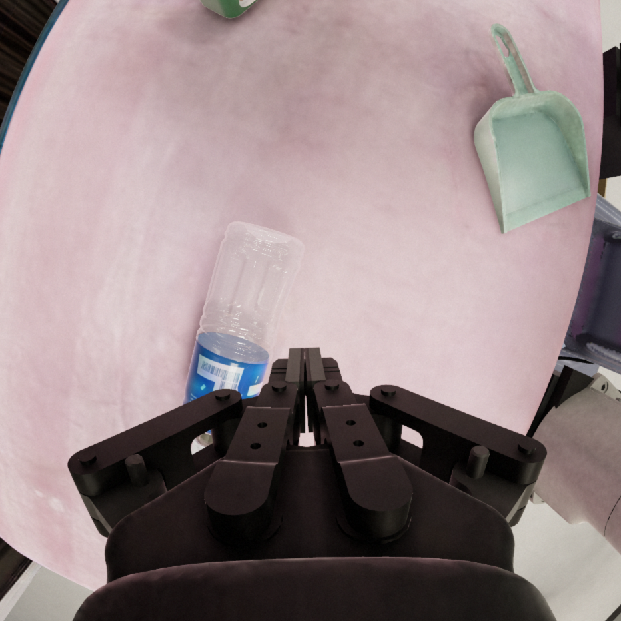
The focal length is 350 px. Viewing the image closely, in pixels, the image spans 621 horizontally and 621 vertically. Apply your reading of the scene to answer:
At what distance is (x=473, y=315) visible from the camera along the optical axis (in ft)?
1.053

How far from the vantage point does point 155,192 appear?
29.0 cm

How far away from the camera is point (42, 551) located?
35.6cm

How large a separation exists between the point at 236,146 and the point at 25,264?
25.8cm

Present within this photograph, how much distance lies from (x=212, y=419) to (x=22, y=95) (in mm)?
432

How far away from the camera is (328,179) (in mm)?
296

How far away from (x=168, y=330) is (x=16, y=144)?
0.926ft

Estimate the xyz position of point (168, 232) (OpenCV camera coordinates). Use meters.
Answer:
(-0.128, -0.070, 0.296)

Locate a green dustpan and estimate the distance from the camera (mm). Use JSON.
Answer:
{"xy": [537, 181], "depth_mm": 300}

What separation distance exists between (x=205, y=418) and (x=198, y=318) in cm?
22.7

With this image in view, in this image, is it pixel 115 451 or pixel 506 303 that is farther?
pixel 506 303

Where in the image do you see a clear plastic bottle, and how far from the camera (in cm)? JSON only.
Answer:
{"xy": [262, 252], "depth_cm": 24.2}

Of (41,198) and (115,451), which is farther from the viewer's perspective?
(41,198)

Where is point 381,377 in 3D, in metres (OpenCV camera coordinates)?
(0.067, 0.063, 0.326)

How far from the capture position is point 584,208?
1.011 ft

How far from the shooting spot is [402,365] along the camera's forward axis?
32.5 cm

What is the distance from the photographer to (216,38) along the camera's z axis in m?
0.266

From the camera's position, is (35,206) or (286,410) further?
(35,206)

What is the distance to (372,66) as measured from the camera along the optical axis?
279 mm
